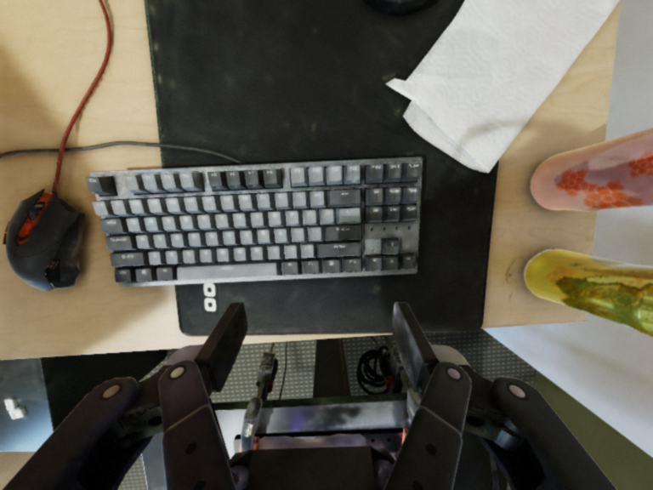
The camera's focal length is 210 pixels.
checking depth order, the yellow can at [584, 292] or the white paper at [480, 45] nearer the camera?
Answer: The yellow can
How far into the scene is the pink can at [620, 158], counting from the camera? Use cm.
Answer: ~17.2 centimetres
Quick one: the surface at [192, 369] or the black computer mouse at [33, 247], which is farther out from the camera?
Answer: The black computer mouse at [33, 247]
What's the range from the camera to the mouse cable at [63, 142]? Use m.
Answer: ~0.235 metres
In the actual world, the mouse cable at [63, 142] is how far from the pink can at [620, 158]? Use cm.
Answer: ~55.1 centimetres
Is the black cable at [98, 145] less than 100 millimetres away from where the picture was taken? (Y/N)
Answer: N
